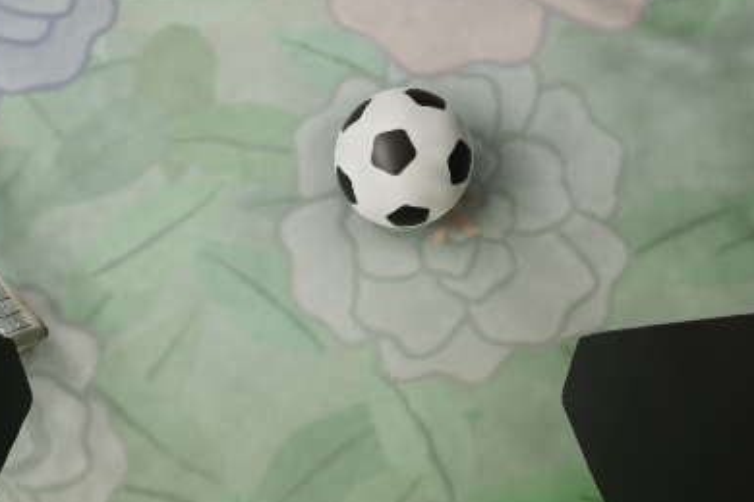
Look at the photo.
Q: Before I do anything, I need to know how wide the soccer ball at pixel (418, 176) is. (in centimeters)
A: 3.4cm.
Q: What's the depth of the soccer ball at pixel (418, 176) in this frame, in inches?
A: 6.2in.
